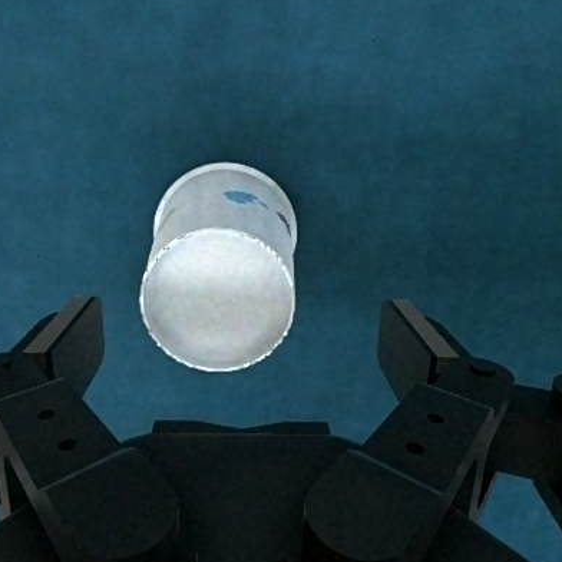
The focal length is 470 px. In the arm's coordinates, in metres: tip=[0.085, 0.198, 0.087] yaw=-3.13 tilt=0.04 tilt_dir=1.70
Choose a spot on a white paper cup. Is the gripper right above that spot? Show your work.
White paper cup: pixel (215, 324)
Going straight down, the gripper lands at: (241, 298)
Gap right in the image ~ -0.009 m
Gap up in the image ~ -0.011 m
Image right, in the arm's axes = (cos(yaw), sin(yaw)) = (cos(-3.13), sin(-3.13)) = (-1.000, -0.012)
Image up, in the arm's axes = (-sin(yaw), cos(yaw)) = (0.012, -1.000)
Move = gap right * image right + gap up * image up = -0.009 * (-1.000, -0.012) + (-0.011) * (0.012, -1.000) = (0.009, 0.011) m
Target = tip + move = (0.085, 0.198) + (0.009, 0.011) = (0.094, 0.209) m
Length of the move = sqrt(0.009**2 + 0.011**2) = 0.014 m
Lined up (within 0.02 m)? 0.014 < 0.02, so yes
